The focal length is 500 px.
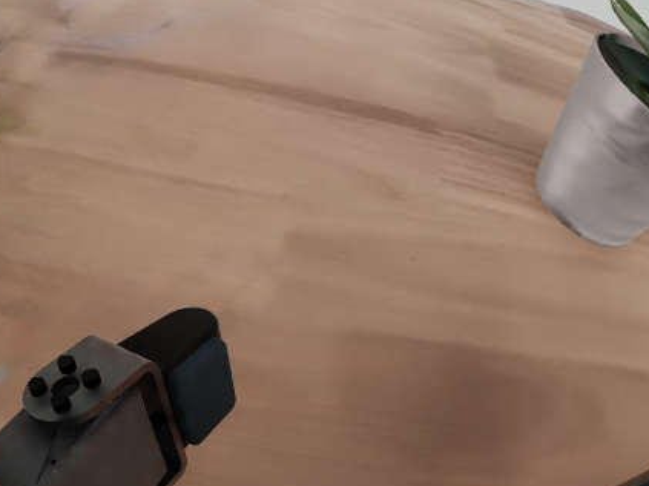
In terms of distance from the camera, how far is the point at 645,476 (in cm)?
12.2

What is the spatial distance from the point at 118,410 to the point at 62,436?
0.013 meters

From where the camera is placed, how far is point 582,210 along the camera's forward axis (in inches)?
10.07

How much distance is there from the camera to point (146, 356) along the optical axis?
0.102 meters

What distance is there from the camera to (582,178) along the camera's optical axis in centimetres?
24.4

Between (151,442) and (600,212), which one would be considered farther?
(600,212)

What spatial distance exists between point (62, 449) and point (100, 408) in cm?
1.1

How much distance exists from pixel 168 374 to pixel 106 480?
0.085 ft

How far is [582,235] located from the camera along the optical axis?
0.268m

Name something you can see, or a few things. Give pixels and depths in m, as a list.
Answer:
- green leafy plant (608, 154): 0.222 m

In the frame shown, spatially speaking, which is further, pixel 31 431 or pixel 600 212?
pixel 600 212

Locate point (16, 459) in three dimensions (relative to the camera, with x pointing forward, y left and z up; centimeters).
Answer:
(7.2, 5.6, -3.7)

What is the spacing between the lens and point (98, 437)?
0.080 m

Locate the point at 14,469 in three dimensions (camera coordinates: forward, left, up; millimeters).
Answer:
(70, 55, -39)

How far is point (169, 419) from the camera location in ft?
0.330

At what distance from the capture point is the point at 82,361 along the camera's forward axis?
92mm

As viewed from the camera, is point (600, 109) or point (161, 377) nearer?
point (161, 377)
